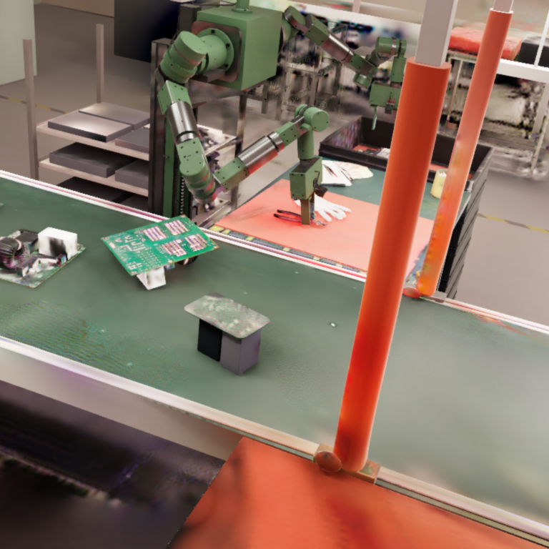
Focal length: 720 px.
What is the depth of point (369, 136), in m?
2.91
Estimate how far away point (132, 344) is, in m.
1.40
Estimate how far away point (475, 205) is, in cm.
271.0
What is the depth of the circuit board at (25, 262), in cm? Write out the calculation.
Physical size ≈ 13.0 cm
Opposite edges: (7, 236), (40, 283)
Size in the image = √((40 − 7)² + (283 − 236)²) = 57 px
Distance = focal length × physical size ÷ size in the image = 720 × 13.0 ÷ 57 = 164.2 cm
